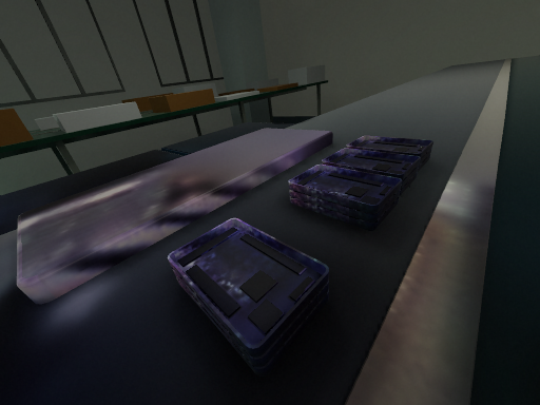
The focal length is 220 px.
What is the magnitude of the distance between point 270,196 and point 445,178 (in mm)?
214

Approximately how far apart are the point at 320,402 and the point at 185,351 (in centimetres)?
7.8

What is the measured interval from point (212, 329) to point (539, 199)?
314mm

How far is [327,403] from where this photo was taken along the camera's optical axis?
100 millimetres

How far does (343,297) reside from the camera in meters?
0.145

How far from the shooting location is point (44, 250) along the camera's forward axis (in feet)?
0.649

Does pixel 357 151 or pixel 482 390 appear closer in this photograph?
pixel 482 390

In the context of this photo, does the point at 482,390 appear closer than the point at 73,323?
Yes

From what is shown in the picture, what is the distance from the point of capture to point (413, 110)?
63.4cm

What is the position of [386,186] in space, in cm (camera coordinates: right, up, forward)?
(12.1, 1.7, 22.7)

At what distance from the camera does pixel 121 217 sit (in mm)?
234

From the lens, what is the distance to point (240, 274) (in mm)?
147

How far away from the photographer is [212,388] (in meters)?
0.111

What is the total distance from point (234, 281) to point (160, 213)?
13.3 cm

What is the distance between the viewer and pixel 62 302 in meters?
0.174

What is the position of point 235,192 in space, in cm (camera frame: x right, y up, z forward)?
(-4.6, 1.3, 29.0)
